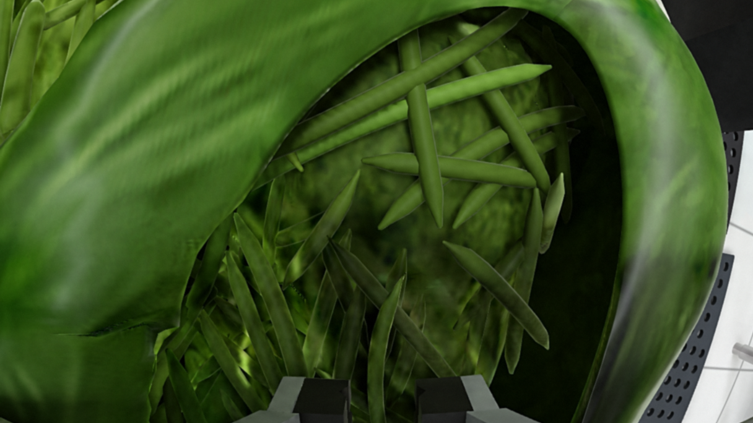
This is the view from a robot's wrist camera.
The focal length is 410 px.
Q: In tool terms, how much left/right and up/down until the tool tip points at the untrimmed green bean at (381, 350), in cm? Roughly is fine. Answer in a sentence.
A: To face the untrimmed green bean at (381, 350) head-on, the hand should translate 0 cm left and 1 cm up.
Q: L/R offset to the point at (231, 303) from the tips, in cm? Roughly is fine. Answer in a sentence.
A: With respect to the gripper tips, the lateral displacement of the point at (231, 303) is 4 cm left.
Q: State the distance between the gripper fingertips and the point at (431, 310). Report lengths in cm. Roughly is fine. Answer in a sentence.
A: The distance from the fingertips to the point at (431, 310) is 3 cm.
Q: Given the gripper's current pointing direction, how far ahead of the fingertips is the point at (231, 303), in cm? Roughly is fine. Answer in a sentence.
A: The forward offset of the point at (231, 303) from the gripper's fingertips along the gripper's axis is 2 cm.
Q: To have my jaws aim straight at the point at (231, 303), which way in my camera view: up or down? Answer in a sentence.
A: Aiming the end effector at the point at (231, 303) requires, in the camera image, a move up.
